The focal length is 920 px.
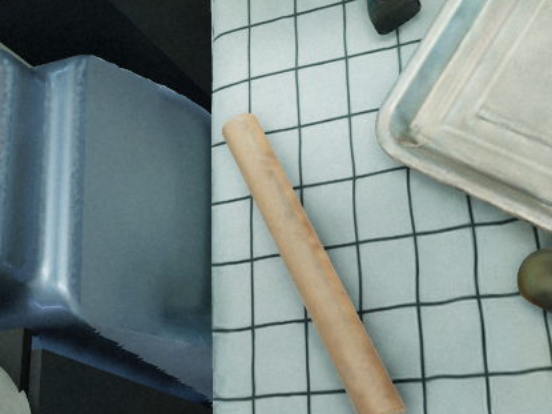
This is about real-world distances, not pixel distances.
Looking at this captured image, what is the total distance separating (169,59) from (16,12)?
0.171 metres

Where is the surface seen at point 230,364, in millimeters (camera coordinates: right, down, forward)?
(-30, 105, 616)

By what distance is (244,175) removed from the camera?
64.1 cm

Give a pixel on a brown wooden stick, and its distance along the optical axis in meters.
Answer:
[374,382], 0.549 meters

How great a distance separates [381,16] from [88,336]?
1.219 ft

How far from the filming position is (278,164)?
639mm

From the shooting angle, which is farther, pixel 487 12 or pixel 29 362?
pixel 29 362

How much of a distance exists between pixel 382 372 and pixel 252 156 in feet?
0.577

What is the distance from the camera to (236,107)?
68.7cm

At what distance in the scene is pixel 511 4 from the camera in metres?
0.623

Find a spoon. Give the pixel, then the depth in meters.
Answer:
(547, 280), 0.537 meters

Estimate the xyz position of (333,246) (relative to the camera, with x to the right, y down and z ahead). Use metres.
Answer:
(0.038, 0.027, 0.616)

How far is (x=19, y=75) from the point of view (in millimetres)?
798

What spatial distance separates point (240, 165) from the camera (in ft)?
2.113

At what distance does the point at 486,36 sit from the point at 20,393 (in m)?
0.414

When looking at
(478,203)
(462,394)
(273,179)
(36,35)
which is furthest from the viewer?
(36,35)

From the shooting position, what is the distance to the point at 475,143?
23.57 inches

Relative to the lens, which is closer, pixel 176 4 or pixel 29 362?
pixel 29 362

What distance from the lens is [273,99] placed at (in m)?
0.675
